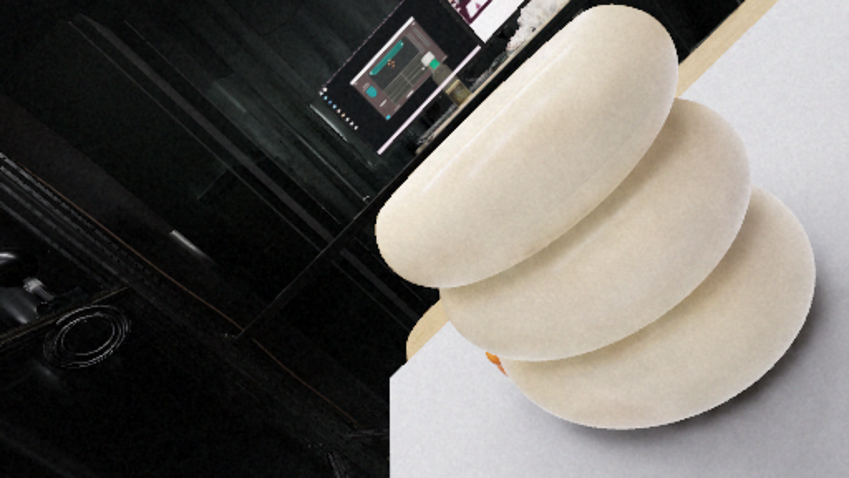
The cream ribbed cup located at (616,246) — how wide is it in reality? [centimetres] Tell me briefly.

Looks like 9.4 cm.

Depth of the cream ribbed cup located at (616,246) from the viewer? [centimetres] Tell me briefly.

7.6 cm from the camera.

